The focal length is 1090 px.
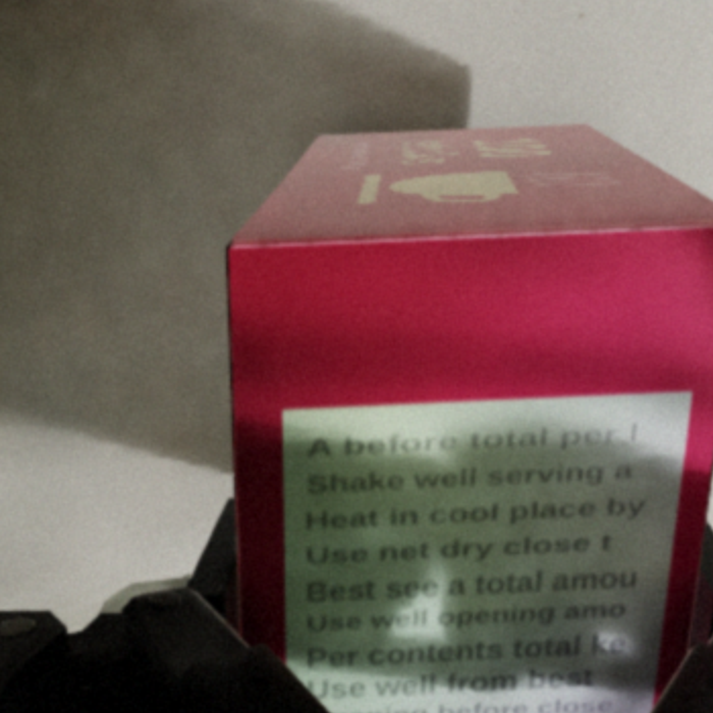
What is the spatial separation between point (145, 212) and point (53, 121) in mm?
36

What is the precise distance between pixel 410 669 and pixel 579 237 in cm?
7.0

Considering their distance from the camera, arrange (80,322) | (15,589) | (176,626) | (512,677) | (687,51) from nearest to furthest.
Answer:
(176,626) → (512,677) → (687,51) → (80,322) → (15,589)

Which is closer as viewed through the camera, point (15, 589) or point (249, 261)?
point (249, 261)

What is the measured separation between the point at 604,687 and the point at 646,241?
70 mm

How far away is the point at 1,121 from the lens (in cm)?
32.8

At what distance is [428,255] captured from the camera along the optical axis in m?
0.15

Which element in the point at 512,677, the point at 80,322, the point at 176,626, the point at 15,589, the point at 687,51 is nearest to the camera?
the point at 176,626

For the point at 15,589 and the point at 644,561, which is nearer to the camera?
the point at 644,561

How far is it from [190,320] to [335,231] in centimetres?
20.1

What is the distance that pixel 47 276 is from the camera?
0.34 metres

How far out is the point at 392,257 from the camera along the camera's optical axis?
0.15m

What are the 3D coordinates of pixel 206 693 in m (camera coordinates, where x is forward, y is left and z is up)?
(0.123, 0.017, -0.038)

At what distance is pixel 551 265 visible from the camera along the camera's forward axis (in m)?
0.15

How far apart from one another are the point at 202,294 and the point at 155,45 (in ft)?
0.24

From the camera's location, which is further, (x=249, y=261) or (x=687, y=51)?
(x=687, y=51)

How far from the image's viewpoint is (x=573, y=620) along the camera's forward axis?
0.533 feet

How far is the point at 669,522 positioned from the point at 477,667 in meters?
0.04

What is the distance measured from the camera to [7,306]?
34.6cm

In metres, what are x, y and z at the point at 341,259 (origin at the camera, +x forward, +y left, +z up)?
(0.146, 0.002, 0.013)

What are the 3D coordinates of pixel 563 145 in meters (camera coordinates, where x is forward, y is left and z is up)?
(0.235, -0.044, 0.045)

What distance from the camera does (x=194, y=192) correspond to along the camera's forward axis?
1.088 ft

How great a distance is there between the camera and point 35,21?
31.8 centimetres
